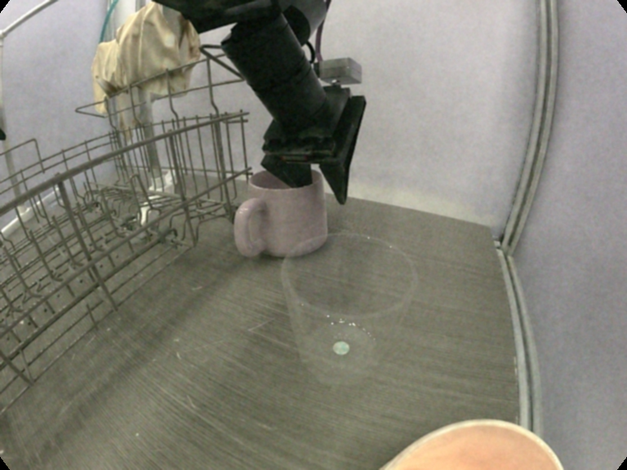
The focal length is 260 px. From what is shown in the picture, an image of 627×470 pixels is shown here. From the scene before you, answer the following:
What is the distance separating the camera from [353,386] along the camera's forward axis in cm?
17.6

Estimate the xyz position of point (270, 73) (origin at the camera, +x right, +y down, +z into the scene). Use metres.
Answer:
(-0.033, -0.125, 0.178)

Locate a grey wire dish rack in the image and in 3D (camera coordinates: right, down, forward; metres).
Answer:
[162, 232], at (-0.175, -0.002, 0.273)

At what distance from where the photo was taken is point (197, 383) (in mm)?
172

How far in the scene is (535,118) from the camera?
0.276 m

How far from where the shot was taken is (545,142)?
281mm

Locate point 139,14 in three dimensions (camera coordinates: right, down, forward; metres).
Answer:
(-0.280, -0.354, 0.251)

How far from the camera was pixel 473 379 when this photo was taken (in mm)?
167

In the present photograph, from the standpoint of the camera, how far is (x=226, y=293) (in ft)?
0.867

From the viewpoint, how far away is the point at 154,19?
0.245 m

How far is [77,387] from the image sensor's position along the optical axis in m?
0.141

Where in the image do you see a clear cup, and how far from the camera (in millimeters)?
(327, 272), 203 millimeters

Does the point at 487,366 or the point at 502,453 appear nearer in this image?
the point at 502,453

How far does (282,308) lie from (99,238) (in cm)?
26.9

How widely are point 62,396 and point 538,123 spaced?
0.666m

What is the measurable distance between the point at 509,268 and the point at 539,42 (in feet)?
1.266

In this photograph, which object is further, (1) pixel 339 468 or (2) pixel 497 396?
(2) pixel 497 396

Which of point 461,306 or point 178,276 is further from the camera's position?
point 178,276

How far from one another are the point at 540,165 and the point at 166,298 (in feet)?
1.818
